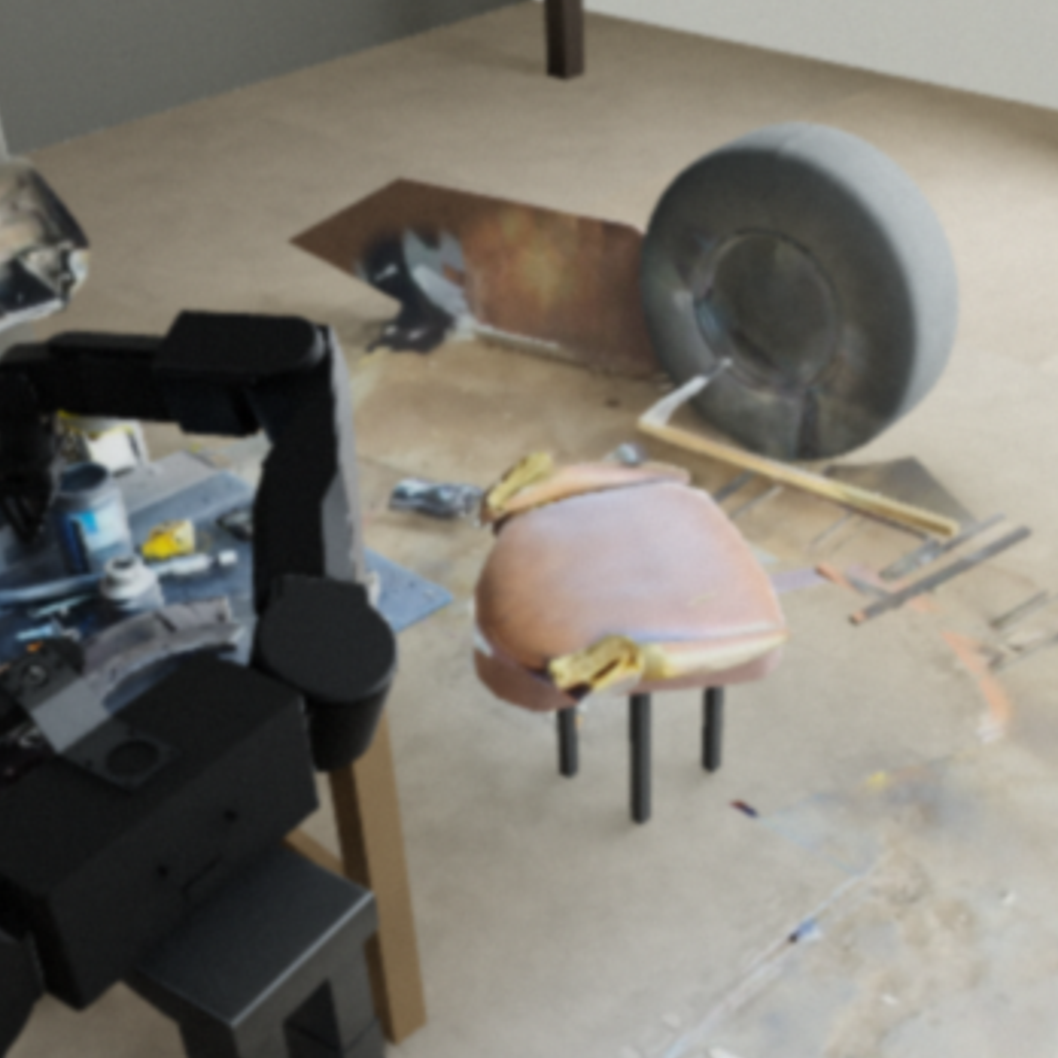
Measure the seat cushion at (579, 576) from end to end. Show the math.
True span ≈ 41.8 cm
Endpoints: (474, 592), (750, 552)
Span in the image = √((750 - 474)² + (592 - 552)²) = 279 px
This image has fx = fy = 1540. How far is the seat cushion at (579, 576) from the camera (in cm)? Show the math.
Depth = focal length · true span / span in the image = 1540 · 41.8 / 279 = 230.7 cm
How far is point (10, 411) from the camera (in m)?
1.58
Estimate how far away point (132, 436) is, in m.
1.93
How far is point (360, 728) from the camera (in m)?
1.27
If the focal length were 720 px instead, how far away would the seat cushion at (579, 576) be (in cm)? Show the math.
Depth = focal length · true span / span in the image = 720 · 41.8 / 279 = 107.9 cm
